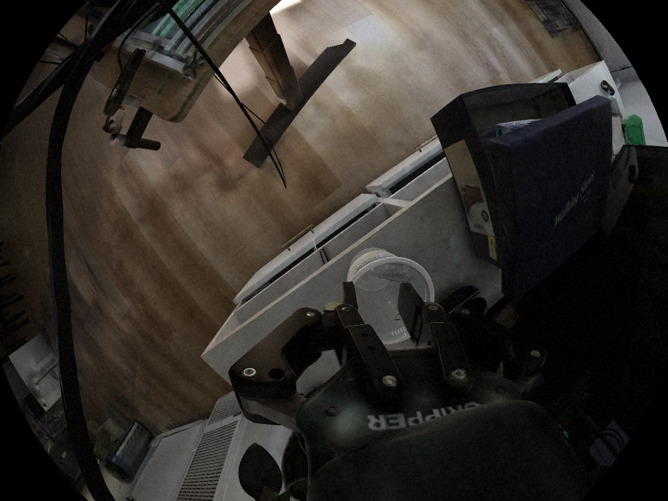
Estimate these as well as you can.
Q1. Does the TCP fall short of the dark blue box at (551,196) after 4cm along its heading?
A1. Yes

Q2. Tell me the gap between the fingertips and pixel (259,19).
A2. 40.4cm

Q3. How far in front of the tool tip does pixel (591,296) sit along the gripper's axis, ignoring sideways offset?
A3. 5.2cm

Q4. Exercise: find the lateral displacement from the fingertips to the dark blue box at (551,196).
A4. Right by 26.1cm

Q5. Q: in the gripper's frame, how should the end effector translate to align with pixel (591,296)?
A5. Right by 40.2cm and down by 6.3cm

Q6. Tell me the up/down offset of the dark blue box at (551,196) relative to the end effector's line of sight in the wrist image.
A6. Up by 8.4cm

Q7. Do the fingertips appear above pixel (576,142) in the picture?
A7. No

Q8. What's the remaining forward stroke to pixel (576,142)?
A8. 6.6cm

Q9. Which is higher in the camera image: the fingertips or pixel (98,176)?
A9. Pixel (98,176)

